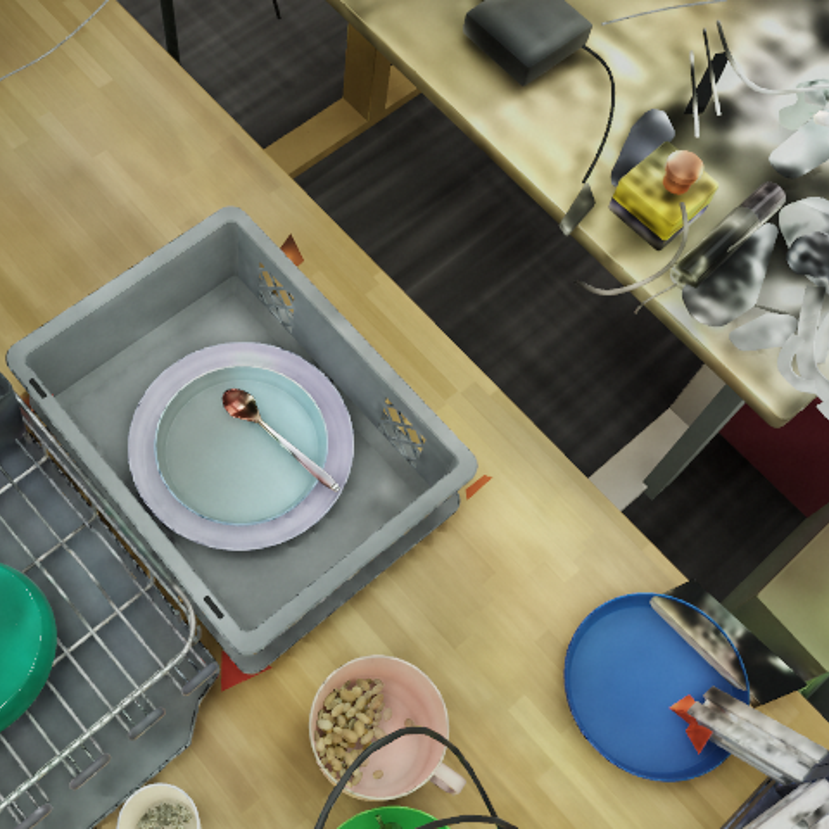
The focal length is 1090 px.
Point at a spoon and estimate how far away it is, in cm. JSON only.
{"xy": [244, 408], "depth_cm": 119.2}
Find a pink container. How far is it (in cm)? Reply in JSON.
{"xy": [401, 691], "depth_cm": 107.3}
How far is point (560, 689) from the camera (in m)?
1.091
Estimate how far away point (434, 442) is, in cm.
108.2
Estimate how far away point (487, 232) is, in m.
2.170
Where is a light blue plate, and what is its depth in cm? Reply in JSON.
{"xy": [221, 474], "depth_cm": 116.3}
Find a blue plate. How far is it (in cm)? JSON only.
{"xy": [613, 674], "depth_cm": 109.8}
